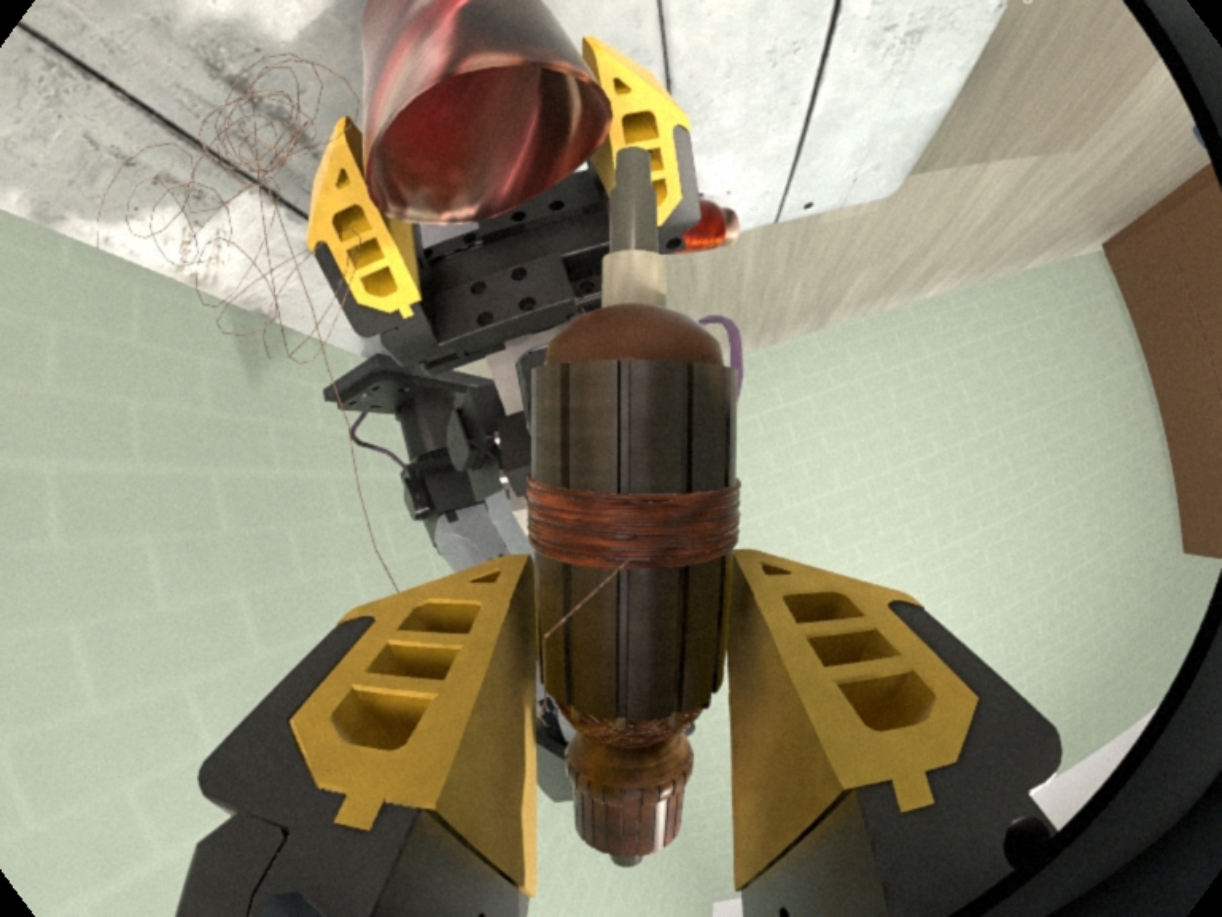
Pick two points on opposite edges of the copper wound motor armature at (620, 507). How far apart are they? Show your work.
True span ≈ 3.2 cm
Edges: (528, 507), (739, 507)
Span in pixels = 739 − 528 = 211 px
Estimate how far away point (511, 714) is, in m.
0.066
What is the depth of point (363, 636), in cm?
6.1
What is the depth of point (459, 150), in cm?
14.8
